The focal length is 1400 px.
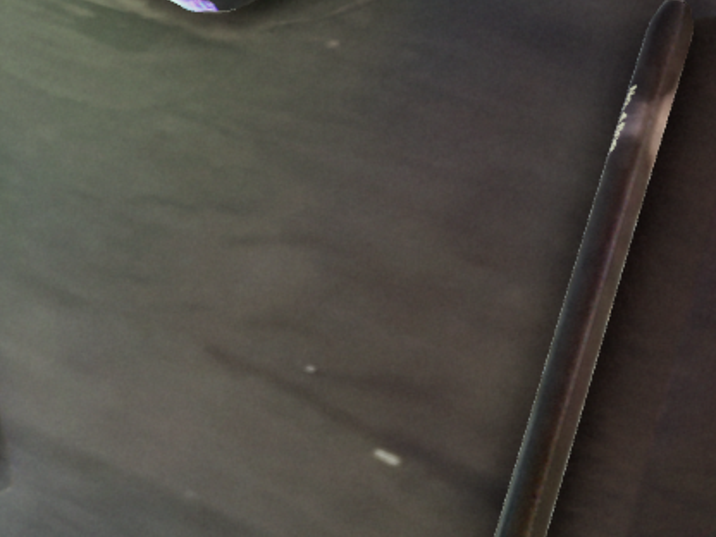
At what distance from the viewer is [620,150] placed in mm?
268

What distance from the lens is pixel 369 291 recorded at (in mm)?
288

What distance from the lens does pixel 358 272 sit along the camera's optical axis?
0.290 meters

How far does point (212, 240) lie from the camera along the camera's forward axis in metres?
0.302

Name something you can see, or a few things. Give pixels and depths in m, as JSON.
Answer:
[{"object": "thin black stick", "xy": [666, 35], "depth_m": 0.271}]

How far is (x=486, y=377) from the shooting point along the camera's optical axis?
0.276 meters

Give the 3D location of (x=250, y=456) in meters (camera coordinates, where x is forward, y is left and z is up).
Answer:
(0.288, 0.021, -0.038)

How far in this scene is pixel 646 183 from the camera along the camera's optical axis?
0.269m

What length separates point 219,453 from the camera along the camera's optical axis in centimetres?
29.0

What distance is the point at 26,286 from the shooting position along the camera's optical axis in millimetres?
313

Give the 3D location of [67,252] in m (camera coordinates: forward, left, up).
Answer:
(0.312, 0.062, 0.004)

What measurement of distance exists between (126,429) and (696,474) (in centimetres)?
11.7
